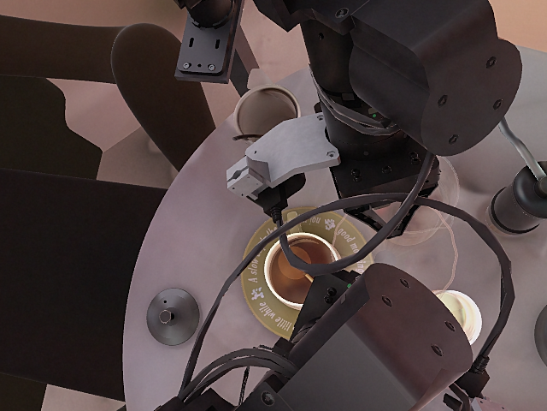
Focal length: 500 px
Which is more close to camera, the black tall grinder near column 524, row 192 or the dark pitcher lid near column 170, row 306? The black tall grinder
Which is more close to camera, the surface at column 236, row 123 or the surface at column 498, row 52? The surface at column 498, row 52
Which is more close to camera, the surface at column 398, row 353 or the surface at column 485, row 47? The surface at column 398, row 353
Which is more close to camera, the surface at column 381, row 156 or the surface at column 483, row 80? The surface at column 483, row 80
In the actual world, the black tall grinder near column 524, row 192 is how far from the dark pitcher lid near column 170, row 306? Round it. 0.44 metres
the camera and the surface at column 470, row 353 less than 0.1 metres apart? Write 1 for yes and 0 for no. 0
